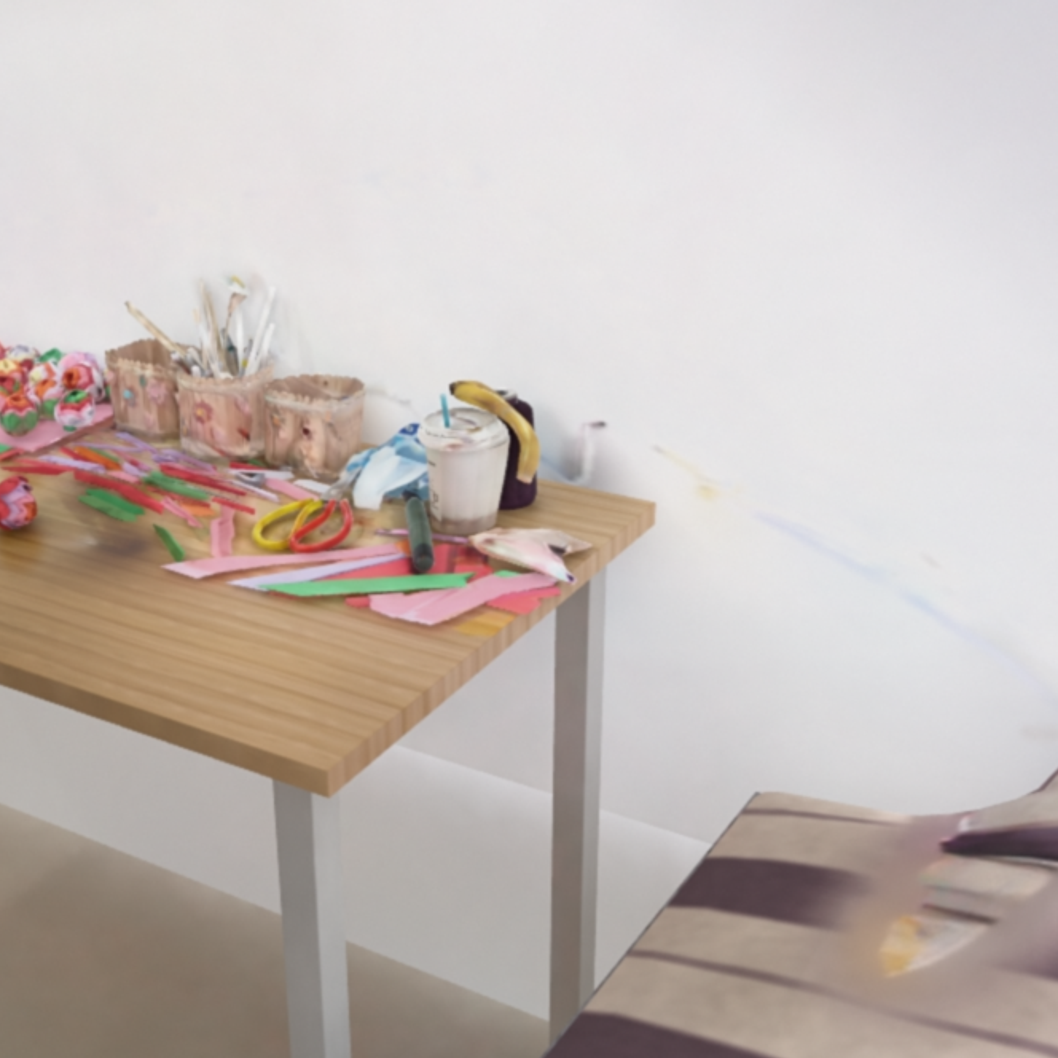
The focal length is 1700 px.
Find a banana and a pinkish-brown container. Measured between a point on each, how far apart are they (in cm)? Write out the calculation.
Banana: at (501, 408), depth ≈ 168.3 cm
Pinkish-brown container: at (321, 403), depth ≈ 184.6 cm
Gap in the image plane ≈ 17.6 cm
Depth gap = 184.6 - 168.3 = 16.3 cm
Distance = sqrt(gap in the image plane^2 + depth gap^2) = sqrt(17.6^2 + 16.3^2) = 24.0 cm
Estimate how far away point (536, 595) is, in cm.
158.8
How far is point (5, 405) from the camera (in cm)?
200.9
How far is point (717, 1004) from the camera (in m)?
1.41
